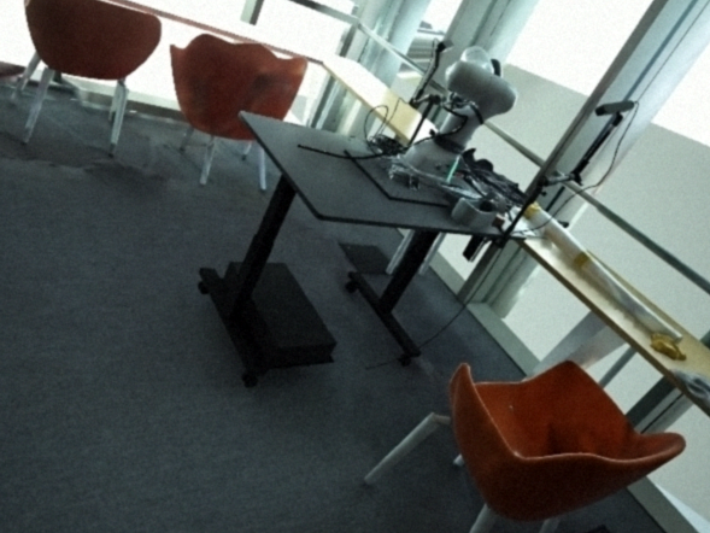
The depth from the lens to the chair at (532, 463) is 3.8 ft.
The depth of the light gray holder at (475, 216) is 5.9 ft.
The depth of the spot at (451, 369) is 8.1 ft.
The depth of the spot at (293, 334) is 6.1 ft.
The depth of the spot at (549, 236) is 7.2 ft.
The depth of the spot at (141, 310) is 6.3 ft.
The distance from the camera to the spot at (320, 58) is 10.7 ft.
